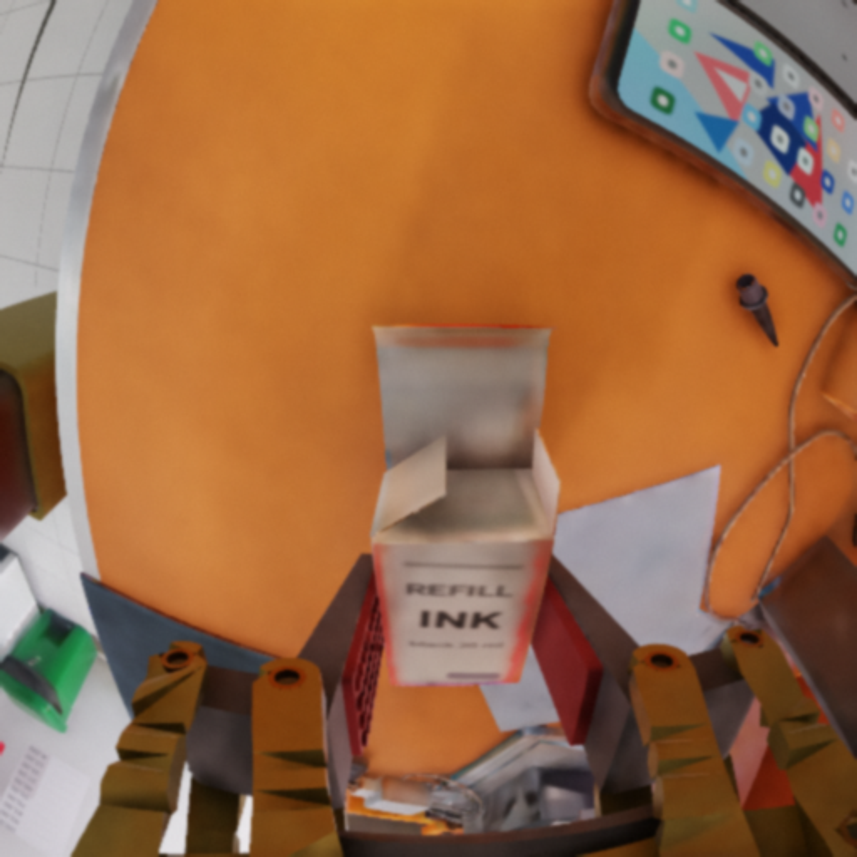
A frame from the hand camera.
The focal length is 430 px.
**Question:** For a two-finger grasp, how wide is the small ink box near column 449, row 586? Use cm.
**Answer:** 4.1 centimetres

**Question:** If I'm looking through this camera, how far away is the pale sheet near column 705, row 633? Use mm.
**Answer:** 229 millimetres

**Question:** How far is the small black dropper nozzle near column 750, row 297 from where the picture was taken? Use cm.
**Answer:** 13.0 centimetres

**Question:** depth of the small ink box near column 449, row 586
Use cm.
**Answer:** 9.6 centimetres

